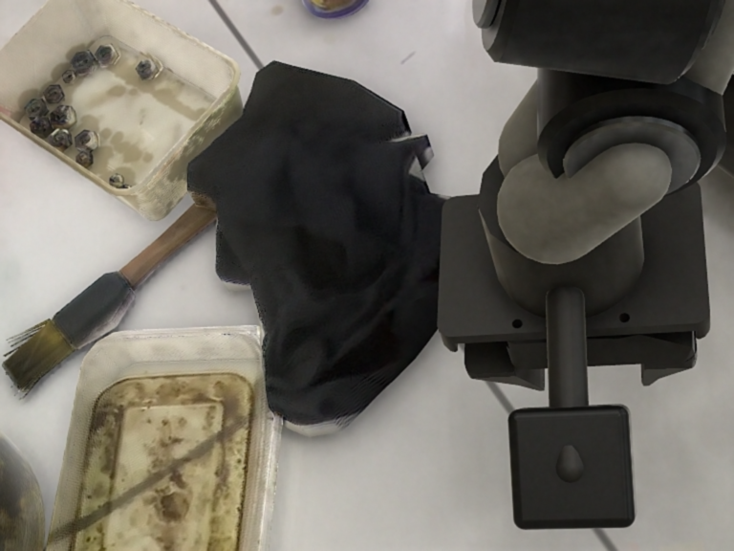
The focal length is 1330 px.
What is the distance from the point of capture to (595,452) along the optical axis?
0.46m

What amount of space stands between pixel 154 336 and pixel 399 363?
0.14m

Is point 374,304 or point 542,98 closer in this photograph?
point 542,98

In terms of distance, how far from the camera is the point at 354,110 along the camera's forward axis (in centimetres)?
79.3

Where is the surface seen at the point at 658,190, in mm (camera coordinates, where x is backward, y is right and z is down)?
(-401, 88, -26)

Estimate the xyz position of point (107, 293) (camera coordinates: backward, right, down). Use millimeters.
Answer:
(-792, -155, 11)

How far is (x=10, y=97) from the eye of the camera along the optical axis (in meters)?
0.88

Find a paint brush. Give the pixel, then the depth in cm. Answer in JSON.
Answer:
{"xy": [111, 298], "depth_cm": 78.9}

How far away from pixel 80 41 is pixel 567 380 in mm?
545

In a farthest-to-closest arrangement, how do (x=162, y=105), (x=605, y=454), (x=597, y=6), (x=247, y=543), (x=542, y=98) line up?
1. (x=162, y=105)
2. (x=247, y=543)
3. (x=605, y=454)
4. (x=542, y=98)
5. (x=597, y=6)

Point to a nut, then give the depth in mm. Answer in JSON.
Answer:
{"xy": [83, 68], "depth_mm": 888}

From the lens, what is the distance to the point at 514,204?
1.472 ft

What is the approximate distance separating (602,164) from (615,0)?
6.6cm

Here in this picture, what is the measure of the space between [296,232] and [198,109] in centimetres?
14.6

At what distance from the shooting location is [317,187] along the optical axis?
774 millimetres

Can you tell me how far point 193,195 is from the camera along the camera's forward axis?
801 mm

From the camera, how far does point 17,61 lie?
87.0 cm

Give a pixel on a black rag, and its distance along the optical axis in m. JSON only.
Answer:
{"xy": [319, 250], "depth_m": 0.751}

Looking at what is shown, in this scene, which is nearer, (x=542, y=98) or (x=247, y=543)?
(x=542, y=98)

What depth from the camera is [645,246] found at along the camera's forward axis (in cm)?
50.7
